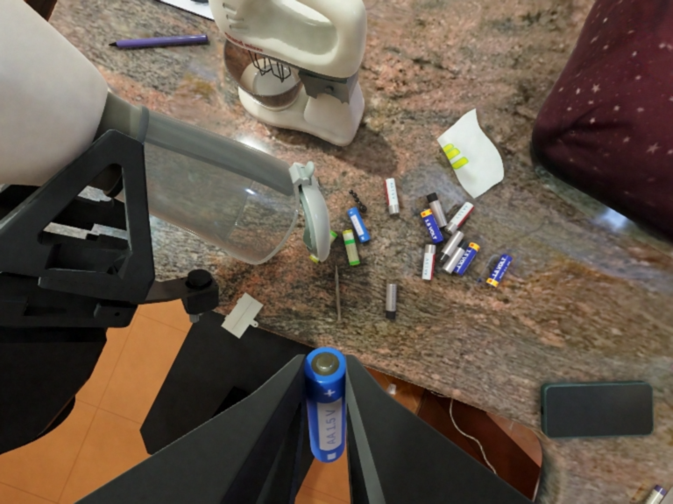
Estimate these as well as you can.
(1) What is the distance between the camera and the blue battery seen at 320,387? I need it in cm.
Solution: 8.5 centimeters
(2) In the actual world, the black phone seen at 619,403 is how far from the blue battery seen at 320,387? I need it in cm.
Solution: 54.8 centimeters
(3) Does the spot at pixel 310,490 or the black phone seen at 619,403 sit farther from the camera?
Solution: the spot at pixel 310,490
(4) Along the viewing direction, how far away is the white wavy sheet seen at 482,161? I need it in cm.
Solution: 40.3 centimeters
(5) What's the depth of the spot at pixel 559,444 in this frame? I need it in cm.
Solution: 40.9 centimeters
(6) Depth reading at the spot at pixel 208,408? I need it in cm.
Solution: 99.9 centimeters
